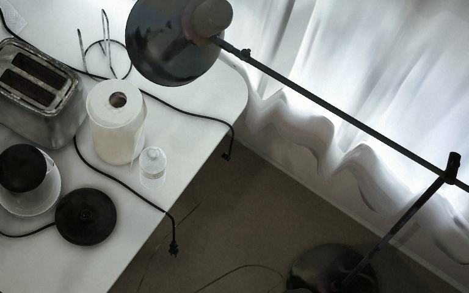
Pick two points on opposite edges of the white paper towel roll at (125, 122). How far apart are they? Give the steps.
True size ~ 12.5 cm
Edges: (91, 130), (144, 119)
Apparent size = sqrt((144 - 91)**2 + (130 - 119)**2) = 54 px
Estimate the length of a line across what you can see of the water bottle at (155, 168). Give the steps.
True size ~ 6.3 cm
Edges: (139, 168), (165, 168)
Apparent size = 165 - 139 = 26 px
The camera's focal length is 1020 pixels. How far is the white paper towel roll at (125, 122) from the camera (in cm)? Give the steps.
Distance = focal length * true size / apparent size = 1020 * 12.5 / 54 = 236.1 cm
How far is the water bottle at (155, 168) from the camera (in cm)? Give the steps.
Distance = focal length * true size / apparent size = 1020 * 6.3 / 26 = 247.2 cm
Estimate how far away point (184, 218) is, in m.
3.251
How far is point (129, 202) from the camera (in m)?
2.489
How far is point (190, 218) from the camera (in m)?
3.258
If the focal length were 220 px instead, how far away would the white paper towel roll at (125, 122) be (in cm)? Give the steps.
Distance = focal length * true size / apparent size = 220 * 12.5 / 54 = 50.9 cm
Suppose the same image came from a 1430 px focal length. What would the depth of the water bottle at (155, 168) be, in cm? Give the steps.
Distance = focal length * true size / apparent size = 1430 * 6.3 / 26 = 346.5 cm
